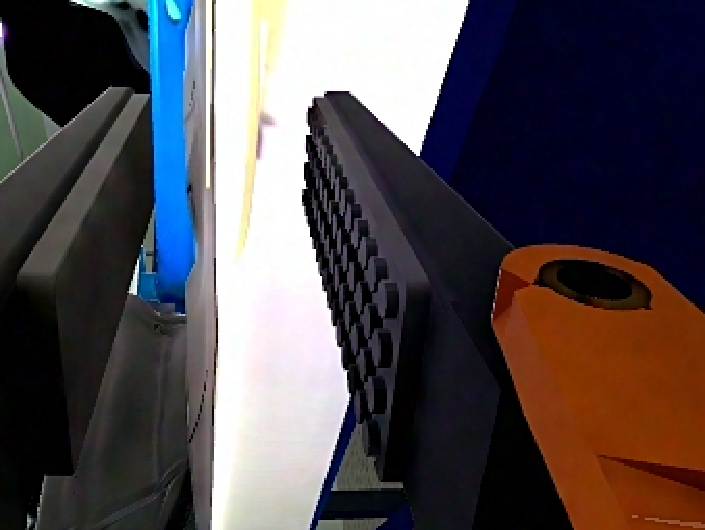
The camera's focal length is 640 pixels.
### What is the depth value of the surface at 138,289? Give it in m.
Looks like 1.090 m.

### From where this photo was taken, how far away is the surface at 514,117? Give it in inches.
Maybe 21.6 in.

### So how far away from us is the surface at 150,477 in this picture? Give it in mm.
823 mm from the camera.

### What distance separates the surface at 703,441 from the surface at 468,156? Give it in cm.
56.0 cm

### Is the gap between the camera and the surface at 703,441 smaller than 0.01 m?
nope

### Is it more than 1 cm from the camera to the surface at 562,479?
yep

